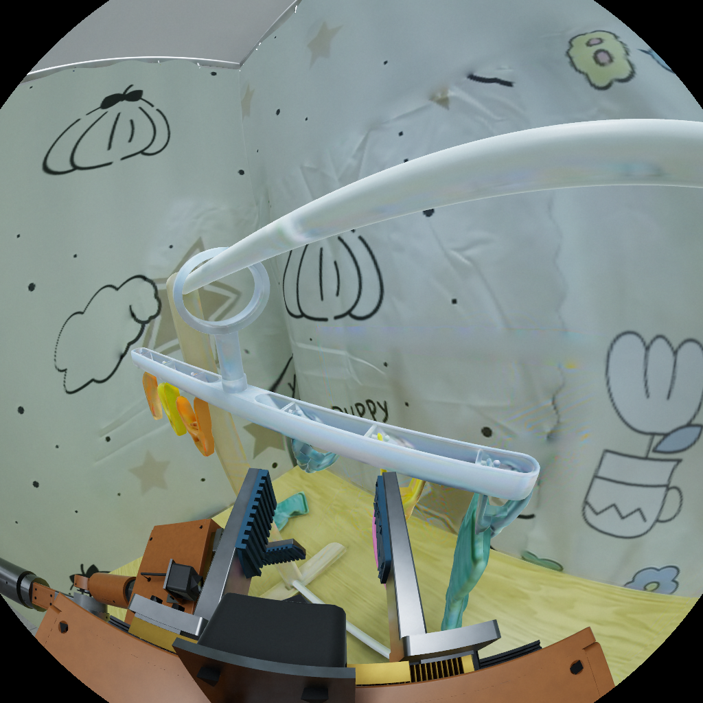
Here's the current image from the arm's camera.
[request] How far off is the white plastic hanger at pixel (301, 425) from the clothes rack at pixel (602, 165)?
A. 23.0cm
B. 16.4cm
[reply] B
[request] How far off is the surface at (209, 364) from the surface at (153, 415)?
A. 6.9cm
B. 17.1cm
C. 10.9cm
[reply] C
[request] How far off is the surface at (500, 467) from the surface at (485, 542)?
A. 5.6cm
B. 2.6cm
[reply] A
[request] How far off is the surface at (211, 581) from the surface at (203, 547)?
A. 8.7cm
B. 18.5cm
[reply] B
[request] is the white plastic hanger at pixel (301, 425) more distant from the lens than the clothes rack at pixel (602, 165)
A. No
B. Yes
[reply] B
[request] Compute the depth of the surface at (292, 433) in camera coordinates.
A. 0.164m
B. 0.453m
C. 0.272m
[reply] A
